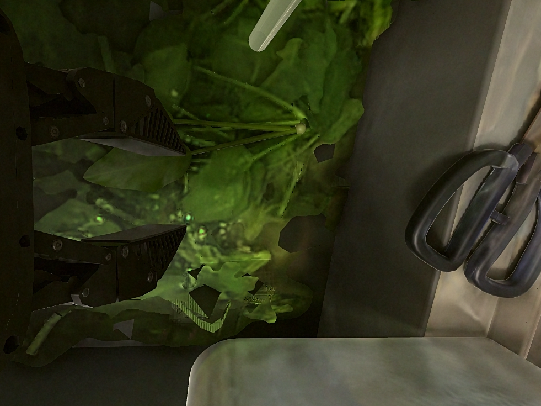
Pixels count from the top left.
How far away from the viewer does the black handled scissors at x=461, y=242 sit?
Answer: 6.4 inches
How far apart are the black handled scissors at x=461, y=242 and the spinach plant at x=148, y=172 in real space, point to point?
Answer: 8.7 inches
How far is the spinach plant at x=148, y=172 from me, looking through this camera?
Answer: 9.5 inches
The point at x=405, y=257 is how far from the point at x=53, y=311?
Answer: 11.2 inches
At what distance from the camera does the point at x=402, y=294 appear?
Answer: 8.0 inches
Quick one: depth of the point at x=405, y=257?
Answer: 8.0 inches
